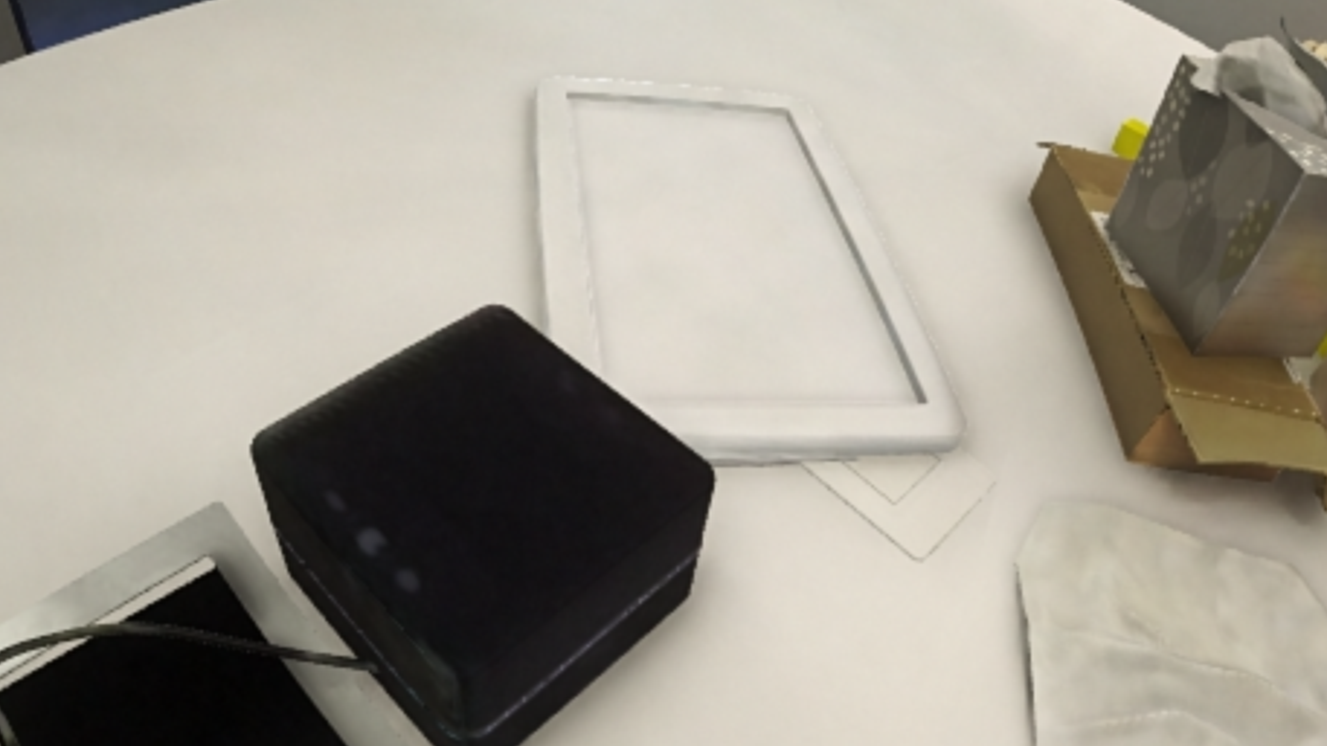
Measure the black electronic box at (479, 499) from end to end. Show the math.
True span ≈ 13.5 cm
Edge pixels: (368, 369), (618, 660)
Apparent span = √((618 − 368)² + (660 − 369)²) = 384 px
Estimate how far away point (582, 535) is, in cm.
27.8
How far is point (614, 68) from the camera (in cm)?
65.8
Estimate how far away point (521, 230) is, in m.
0.499
